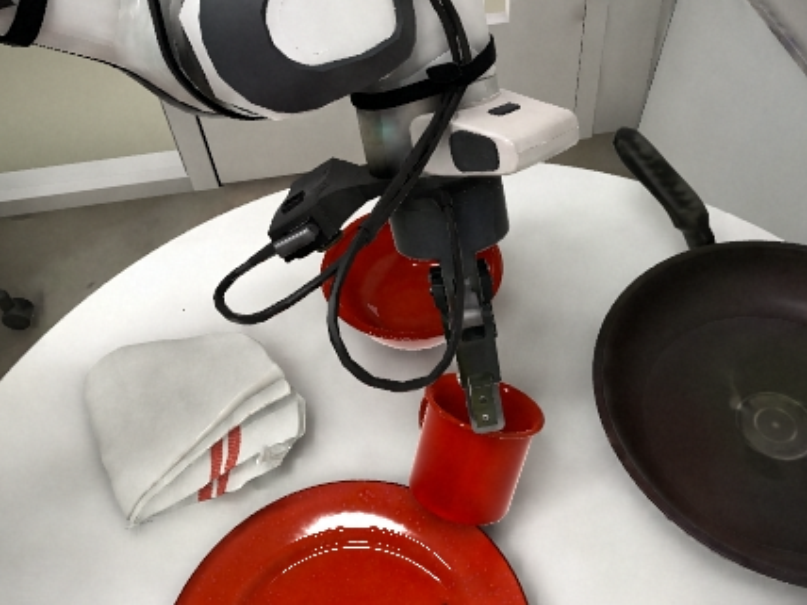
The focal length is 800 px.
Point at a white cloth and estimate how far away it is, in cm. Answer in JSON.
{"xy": [168, 443], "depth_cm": 65.1}
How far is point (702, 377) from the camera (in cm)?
69.8
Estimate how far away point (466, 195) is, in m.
0.472
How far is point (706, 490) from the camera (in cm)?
62.9
